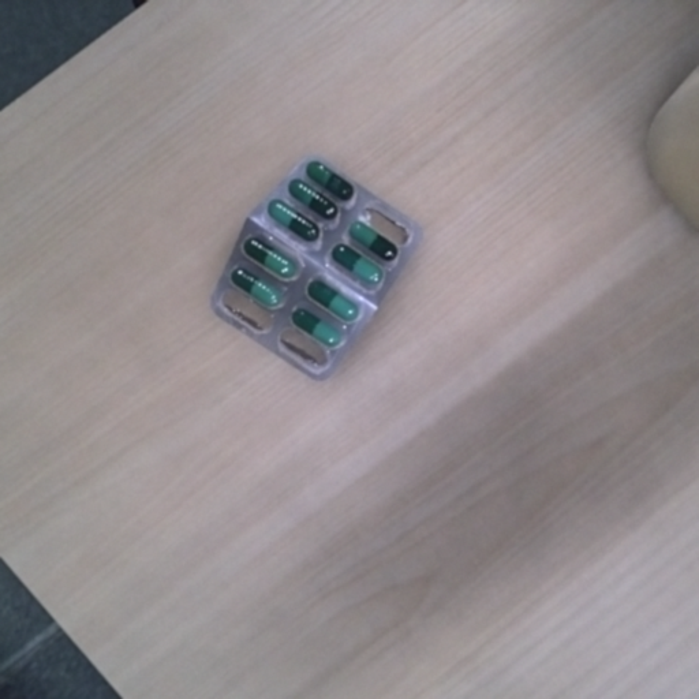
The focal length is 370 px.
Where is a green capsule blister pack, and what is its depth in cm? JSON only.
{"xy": [291, 264], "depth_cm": 12.8}
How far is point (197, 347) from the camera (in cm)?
15.0
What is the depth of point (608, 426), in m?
0.158
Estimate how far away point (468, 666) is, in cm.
15.9
